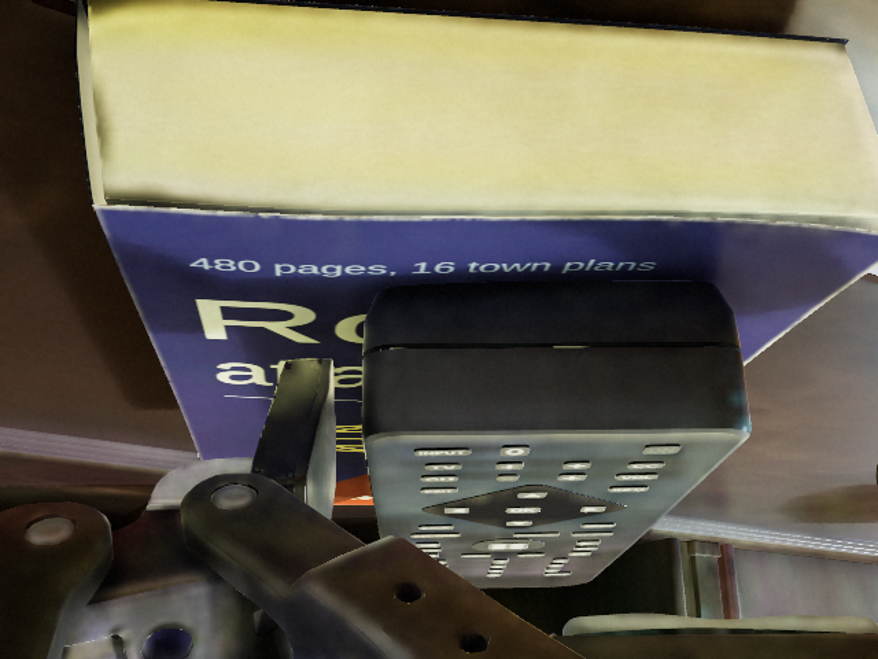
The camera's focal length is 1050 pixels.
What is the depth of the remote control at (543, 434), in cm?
14.6
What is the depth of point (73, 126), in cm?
17.1
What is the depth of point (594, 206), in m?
0.137
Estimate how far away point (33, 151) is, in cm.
17.8
